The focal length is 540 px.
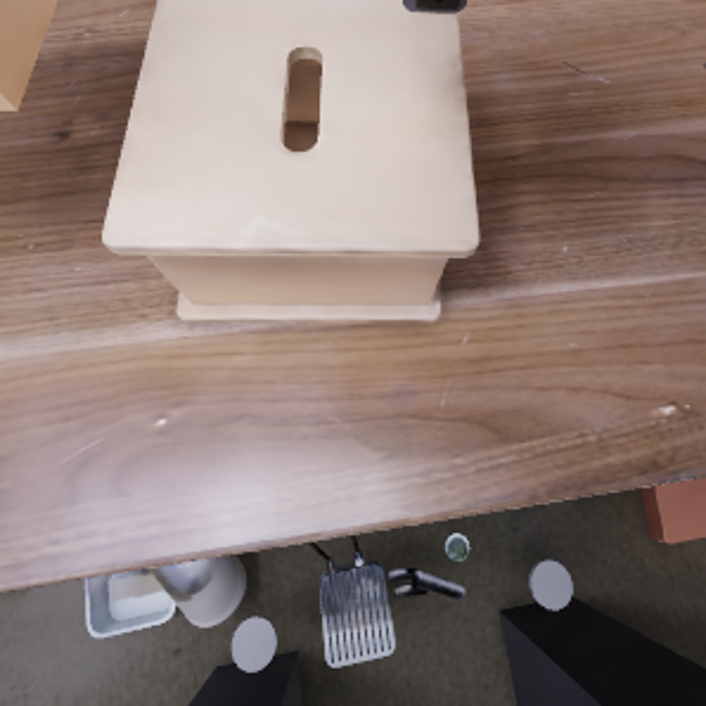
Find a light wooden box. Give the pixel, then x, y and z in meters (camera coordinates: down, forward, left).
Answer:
(335,200), at (-0.067, 0.212, 0.006)

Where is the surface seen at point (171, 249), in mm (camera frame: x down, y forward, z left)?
(-45, 210, 70)

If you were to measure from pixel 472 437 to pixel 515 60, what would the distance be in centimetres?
26.9

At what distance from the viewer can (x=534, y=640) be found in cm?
91.3

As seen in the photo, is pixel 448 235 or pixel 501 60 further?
pixel 501 60

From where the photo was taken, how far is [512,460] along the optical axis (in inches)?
11.93

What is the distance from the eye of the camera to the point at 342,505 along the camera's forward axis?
0.987 feet

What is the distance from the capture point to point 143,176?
21.4cm

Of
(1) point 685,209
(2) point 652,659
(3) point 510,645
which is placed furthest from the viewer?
(3) point 510,645

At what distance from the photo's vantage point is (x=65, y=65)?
0.353 meters

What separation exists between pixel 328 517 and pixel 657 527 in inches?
39.96

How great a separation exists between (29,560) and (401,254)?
232 mm

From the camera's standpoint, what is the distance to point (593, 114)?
1.122 ft

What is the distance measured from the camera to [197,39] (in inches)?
8.95

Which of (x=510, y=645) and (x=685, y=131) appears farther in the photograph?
(x=510, y=645)

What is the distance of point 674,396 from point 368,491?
0.584 ft

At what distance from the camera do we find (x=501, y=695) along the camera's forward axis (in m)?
1.094

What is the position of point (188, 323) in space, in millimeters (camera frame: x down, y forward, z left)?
(-26, 318, 92)
